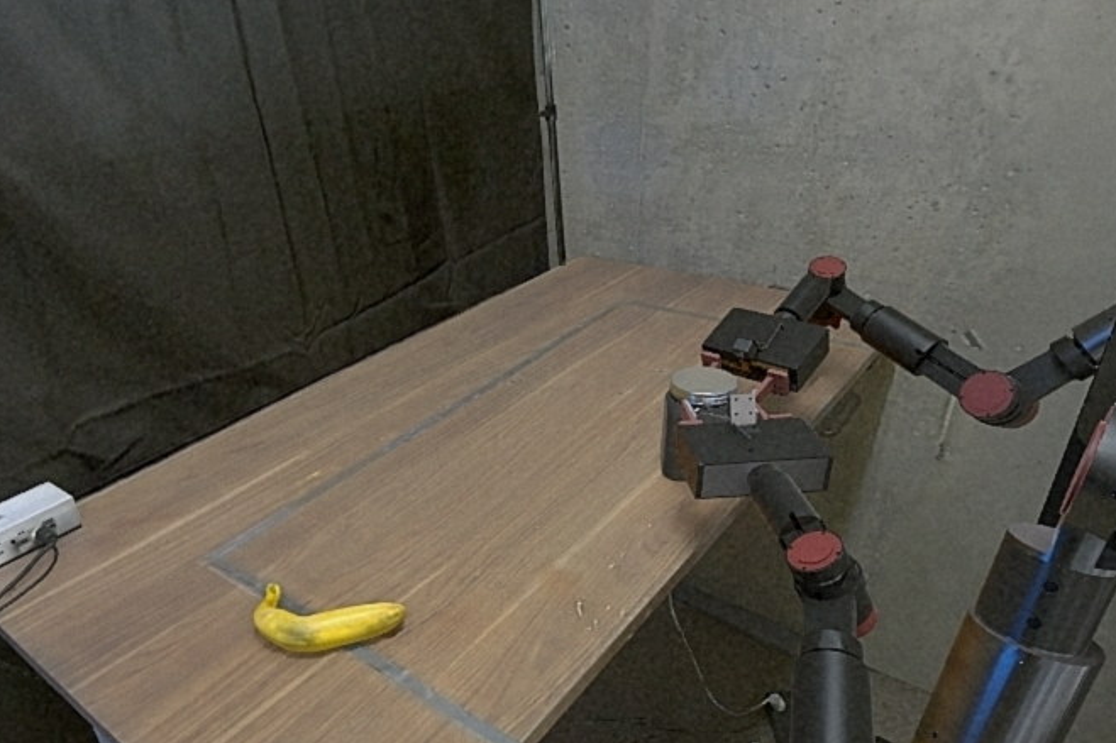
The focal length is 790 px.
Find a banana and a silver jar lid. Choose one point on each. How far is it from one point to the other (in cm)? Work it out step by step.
Banana: pixel (280, 620), depth ≈ 81.8 cm
Silver jar lid: pixel (708, 378), depth ≈ 101.5 cm
Offset across the image ≈ 57.3 cm
Depth offset = 101.5 - 81.8 = 19.7 cm
Distance = √(offset across the image² + depth offset²) = √(57.3² + 19.7²) = 60.6 cm
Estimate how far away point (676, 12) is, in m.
1.555
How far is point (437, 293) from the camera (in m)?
1.586
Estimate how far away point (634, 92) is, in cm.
167.5
